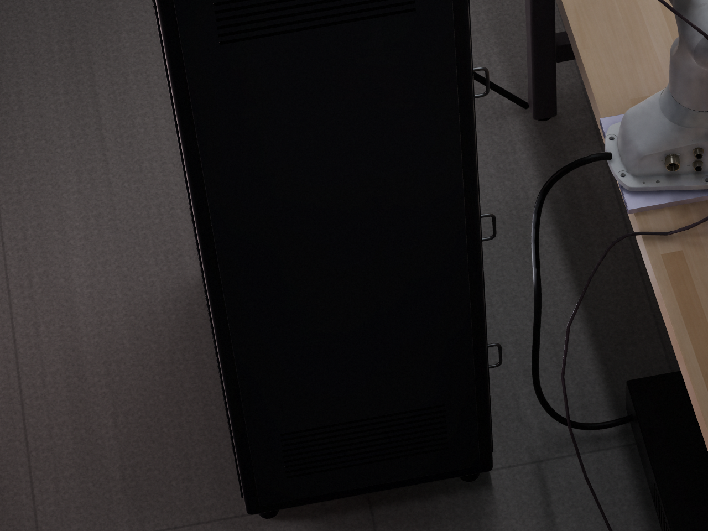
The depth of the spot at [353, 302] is 4.5 meters.
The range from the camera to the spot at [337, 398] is 4.7 meters.
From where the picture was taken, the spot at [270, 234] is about 4.4 meters away.
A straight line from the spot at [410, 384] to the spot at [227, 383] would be 0.3 meters long.
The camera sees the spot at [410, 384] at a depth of 4.7 meters.
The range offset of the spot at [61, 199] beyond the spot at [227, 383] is 0.9 meters.
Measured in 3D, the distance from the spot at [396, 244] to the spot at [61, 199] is 1.3 meters.
